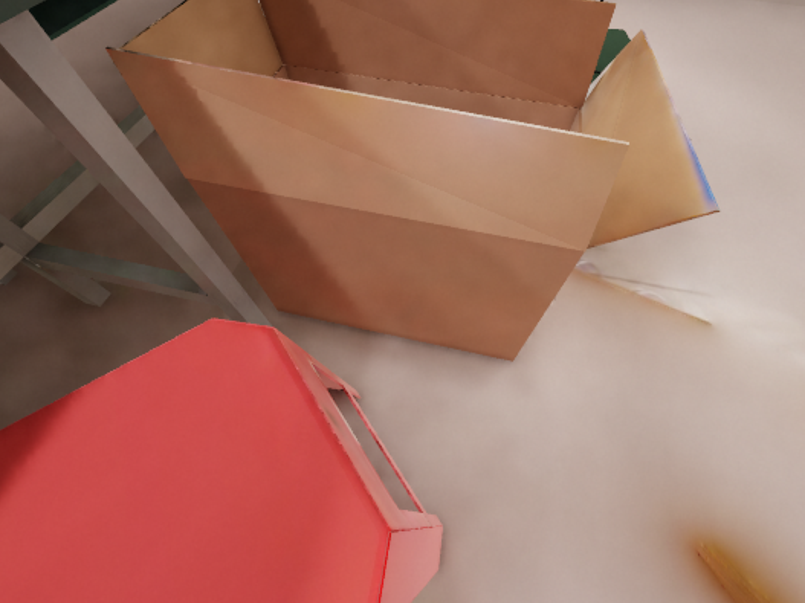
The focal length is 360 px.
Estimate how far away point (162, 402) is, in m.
0.319
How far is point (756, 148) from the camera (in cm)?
130.3
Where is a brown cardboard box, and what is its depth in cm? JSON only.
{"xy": [371, 109], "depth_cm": 37.7}
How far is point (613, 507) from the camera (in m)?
0.695
